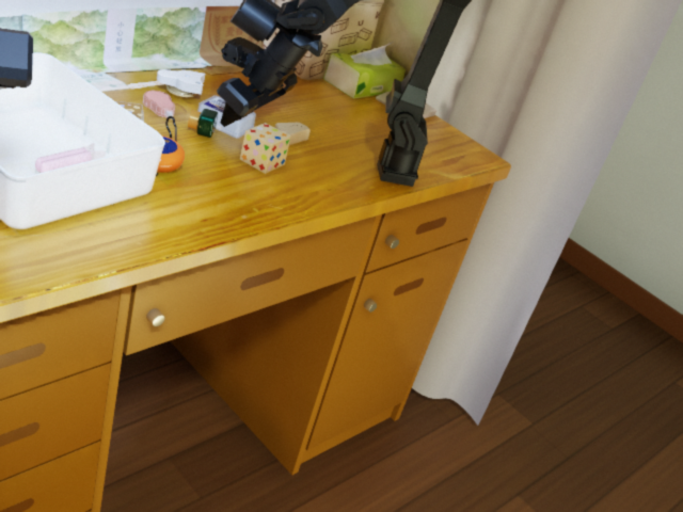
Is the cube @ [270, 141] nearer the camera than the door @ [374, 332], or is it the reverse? the cube
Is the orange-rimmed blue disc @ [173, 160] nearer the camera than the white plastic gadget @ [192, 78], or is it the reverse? the orange-rimmed blue disc
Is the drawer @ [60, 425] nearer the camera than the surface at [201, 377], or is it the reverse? the drawer @ [60, 425]
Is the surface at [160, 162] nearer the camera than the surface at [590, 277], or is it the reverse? the surface at [160, 162]
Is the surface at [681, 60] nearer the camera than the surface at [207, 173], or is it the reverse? the surface at [207, 173]
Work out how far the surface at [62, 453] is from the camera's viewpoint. approx. 4.2 feet
